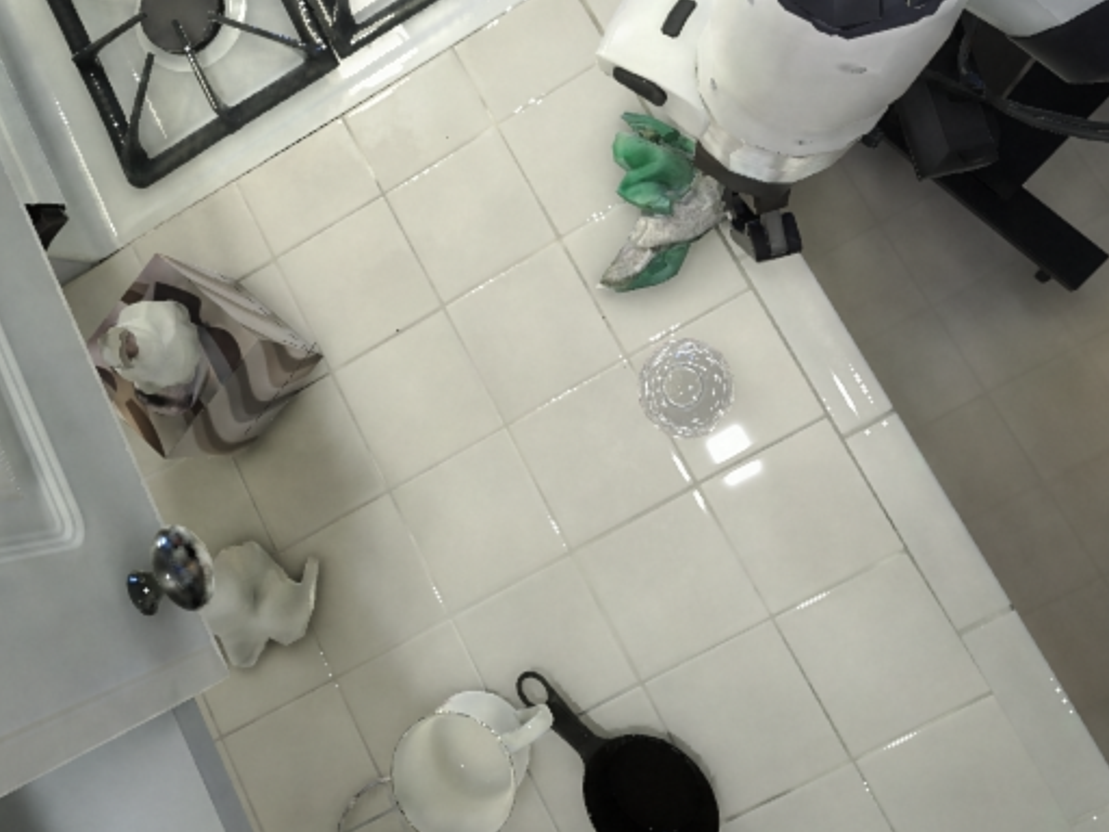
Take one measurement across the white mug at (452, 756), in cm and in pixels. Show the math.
Real span ≈ 8.7 cm
Edge pixels: (403, 735), (517, 786)
Span in the image = √((517 - 403)² + (786 - 735)²) = 125 px
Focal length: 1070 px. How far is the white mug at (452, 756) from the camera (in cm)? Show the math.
Depth = focal length × real span / span in the image = 1070 × 8.7 / 125 = 74.5 cm
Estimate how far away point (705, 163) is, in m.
0.564
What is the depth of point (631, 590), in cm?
82.2
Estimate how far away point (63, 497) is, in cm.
36.6
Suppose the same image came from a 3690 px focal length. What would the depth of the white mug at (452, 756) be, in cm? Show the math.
Depth = focal length × real span / span in the image = 3690 × 8.7 / 125 = 256.8 cm
